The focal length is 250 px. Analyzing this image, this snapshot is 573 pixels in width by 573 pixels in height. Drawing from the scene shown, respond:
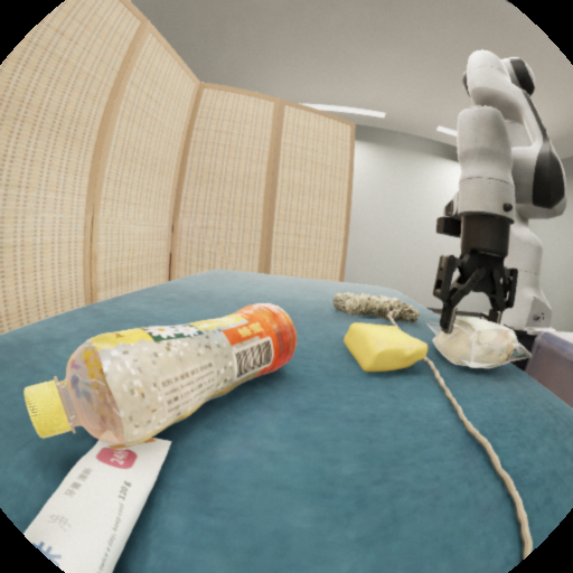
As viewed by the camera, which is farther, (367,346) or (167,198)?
(167,198)

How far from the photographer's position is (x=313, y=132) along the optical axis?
123.2 cm

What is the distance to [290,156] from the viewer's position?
3.987ft

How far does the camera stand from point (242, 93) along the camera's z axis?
103.0 cm

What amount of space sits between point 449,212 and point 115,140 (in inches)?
36.57

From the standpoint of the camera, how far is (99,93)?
43.0cm

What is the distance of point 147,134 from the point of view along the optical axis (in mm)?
727

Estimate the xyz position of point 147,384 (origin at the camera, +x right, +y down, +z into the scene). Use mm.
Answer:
(-71, 50, 106)

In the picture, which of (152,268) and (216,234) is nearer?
(152,268)

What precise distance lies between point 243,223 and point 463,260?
3.525 feet

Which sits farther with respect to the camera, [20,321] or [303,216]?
[303,216]

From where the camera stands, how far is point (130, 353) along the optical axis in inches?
4.30

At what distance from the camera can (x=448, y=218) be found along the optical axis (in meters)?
0.316

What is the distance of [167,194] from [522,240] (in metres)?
1.281

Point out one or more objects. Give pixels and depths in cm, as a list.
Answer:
- beige cord (497, 468): 9.0 cm
- yellow block (402, 351): 23.9 cm
- plastic drink bottle (113, 372): 9.6 cm

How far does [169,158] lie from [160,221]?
28.8 centimetres

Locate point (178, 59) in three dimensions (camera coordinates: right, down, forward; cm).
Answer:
(-47.3, -99.3, 69.7)

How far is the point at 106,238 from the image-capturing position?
26.41 inches
